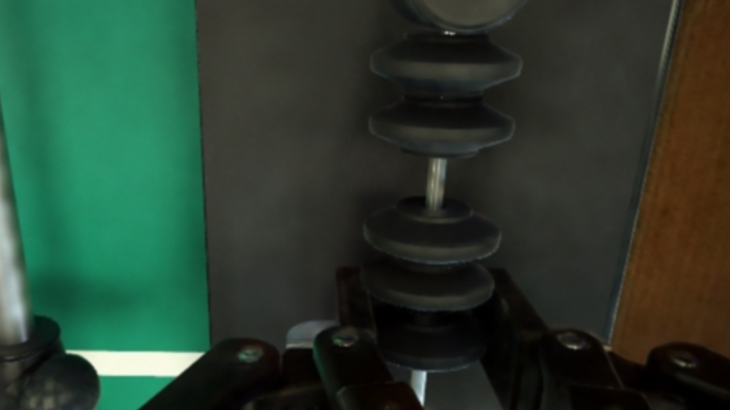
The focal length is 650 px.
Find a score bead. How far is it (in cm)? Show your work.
Pixel: (463, 55)
Edges: (370, 64), (521, 64)
Size in pixels = 521 - 370 = 151 px
Actual size ≈ 3.0 cm
Depth = focal length · actual size / size in pixels = 650 · 3.0 / 151 = 12.9 cm
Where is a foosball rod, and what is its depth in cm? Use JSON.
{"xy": [30, 369], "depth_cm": 22.5}
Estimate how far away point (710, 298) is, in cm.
112.2
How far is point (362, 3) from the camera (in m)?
0.154
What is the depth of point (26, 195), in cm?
29.6
